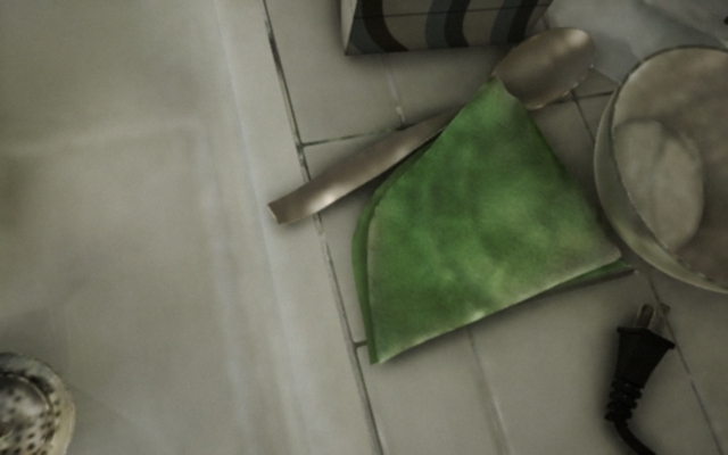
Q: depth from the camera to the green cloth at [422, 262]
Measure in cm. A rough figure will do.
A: approximately 24 centimetres
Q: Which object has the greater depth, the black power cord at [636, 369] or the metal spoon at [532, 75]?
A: the metal spoon
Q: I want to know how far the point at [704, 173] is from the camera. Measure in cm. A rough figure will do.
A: approximately 28 centimetres
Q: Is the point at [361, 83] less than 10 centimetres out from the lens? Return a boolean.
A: false
